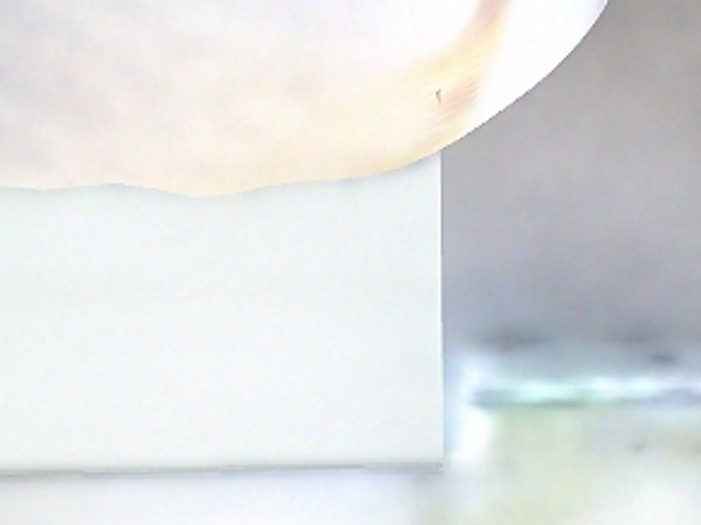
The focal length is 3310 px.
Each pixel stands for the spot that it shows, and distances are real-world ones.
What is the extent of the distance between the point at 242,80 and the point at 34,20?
0.552 feet

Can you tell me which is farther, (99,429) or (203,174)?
(99,429)

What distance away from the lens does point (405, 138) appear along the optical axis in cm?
270.9

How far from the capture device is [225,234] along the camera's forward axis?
2.809 metres

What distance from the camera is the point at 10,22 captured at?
2592 mm

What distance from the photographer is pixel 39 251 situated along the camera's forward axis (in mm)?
2823

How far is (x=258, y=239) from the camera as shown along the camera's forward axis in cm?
281.3

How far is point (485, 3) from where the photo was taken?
267.3 centimetres

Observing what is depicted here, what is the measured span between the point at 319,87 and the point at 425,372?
1.264 feet

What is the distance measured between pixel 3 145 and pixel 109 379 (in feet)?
1.060

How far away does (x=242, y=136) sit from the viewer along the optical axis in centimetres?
266.5

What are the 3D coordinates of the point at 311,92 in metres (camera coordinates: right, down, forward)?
(-0.031, -0.135, 2.637)

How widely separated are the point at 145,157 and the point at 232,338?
26.6 cm

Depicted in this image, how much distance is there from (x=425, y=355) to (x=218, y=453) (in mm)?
226

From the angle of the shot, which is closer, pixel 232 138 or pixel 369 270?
pixel 232 138

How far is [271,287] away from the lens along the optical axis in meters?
2.853

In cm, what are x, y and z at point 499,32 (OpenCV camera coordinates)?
(12.2, -18.8, 271.0)

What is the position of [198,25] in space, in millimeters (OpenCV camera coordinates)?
(-117, -184, 2577)

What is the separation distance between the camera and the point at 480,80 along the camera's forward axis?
272.2 cm

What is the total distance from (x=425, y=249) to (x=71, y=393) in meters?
0.360
